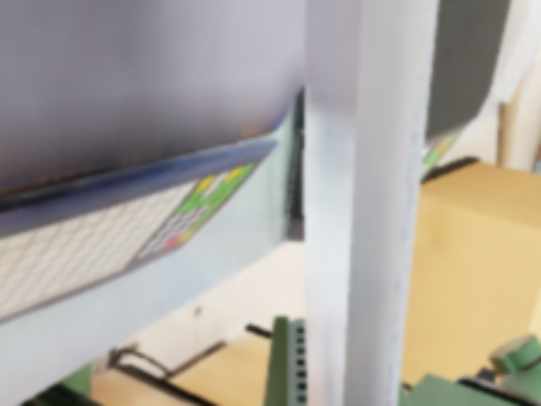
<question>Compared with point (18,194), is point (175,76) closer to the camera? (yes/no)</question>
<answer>No.</answer>
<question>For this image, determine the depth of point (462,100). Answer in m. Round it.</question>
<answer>Around 0.96 meters.</answer>
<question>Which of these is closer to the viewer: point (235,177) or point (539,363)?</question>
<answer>Point (235,177).</answer>
